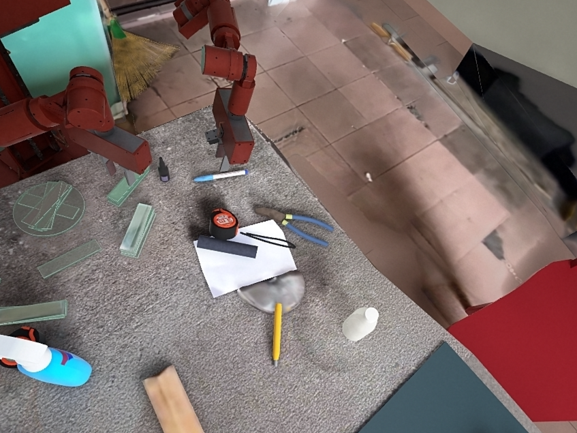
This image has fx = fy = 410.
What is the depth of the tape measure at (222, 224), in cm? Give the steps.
True span ≈ 6.6 cm
Opposite edges: (209, 223), (238, 226)
Apparent span = √((238 - 209)² + (226 - 223)²) = 29 px
Distance from the camera = focal length · true span / apparent span = 410 · 6.6 / 29 = 93.3 cm
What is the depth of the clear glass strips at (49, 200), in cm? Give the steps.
True span ≈ 12.0 cm
Opposite edges: (27, 224), (66, 183)
Apparent span = √((66 - 27)² + (224 - 183)²) = 57 px
Distance from the camera = focal length · true span / apparent span = 410 · 12.0 / 57 = 86.3 cm
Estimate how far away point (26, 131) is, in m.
0.690
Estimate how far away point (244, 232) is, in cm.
102.5
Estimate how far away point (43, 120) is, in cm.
68.3
